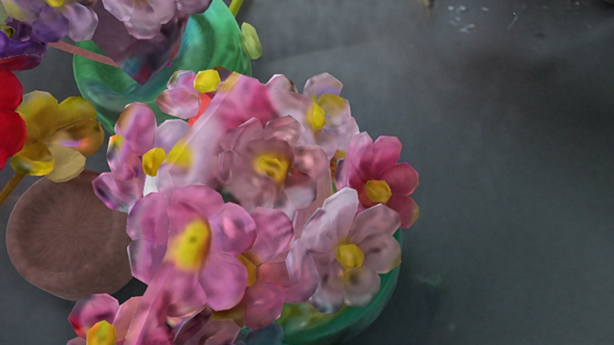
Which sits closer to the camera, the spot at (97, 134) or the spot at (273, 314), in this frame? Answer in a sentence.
The spot at (273, 314) is nearer.
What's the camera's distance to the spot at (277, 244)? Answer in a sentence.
The spot at (277, 244) sits about 19.3 centimetres away.
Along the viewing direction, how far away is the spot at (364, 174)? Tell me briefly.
Approximately 21.6 centimetres.
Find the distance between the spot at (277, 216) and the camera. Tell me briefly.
About 19.1 centimetres.
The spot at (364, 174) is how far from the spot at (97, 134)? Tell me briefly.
Looks like 8.4 centimetres.
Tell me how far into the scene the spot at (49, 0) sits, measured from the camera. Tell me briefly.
Roughly 22.3 centimetres from the viewpoint.
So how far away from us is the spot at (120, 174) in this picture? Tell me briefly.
Somewhere near 18.7 centimetres.
